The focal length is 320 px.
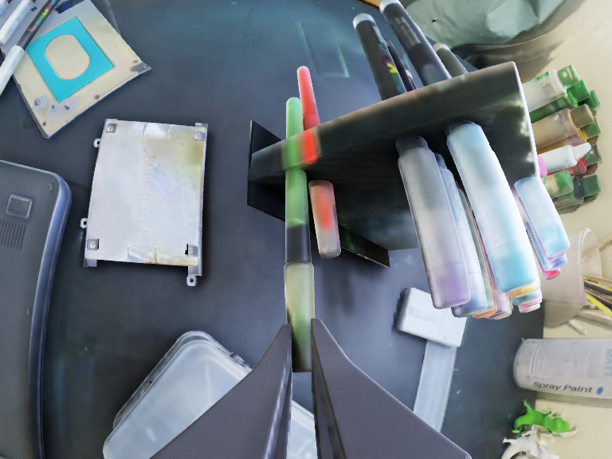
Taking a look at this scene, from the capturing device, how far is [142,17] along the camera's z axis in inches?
8.02

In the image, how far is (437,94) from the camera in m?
0.091

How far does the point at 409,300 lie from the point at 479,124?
0.179 m

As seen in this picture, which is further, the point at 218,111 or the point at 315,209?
the point at 218,111

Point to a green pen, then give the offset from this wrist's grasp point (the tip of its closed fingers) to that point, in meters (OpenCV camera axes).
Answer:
[301,292], offset (0.000, -0.015, 0.002)

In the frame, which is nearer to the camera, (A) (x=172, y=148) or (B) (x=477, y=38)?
(A) (x=172, y=148)

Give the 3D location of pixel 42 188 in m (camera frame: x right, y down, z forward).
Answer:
(-0.155, -0.024, 0.142)

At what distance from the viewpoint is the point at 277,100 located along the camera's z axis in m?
0.238

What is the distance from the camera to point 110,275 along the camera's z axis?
0.557 ft

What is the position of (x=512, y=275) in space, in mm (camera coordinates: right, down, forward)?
(53, 12, 69)

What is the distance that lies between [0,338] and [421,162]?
9.02 inches

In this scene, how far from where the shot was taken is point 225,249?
202mm

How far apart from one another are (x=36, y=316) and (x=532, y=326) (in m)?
0.495

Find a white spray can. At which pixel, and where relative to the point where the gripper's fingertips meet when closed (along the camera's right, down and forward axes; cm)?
(584,370), offset (28.4, 10.6, 10.3)

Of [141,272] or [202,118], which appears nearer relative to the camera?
[141,272]

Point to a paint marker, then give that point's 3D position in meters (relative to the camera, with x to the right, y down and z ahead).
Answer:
[531,199], at (0.094, -0.012, 0.109)

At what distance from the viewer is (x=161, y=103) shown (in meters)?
0.201

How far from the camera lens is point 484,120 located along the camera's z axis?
0.282 ft

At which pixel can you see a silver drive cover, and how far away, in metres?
(130,195), 0.175 metres

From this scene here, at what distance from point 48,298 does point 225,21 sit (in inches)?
10.05

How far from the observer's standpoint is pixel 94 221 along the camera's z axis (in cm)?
16.3
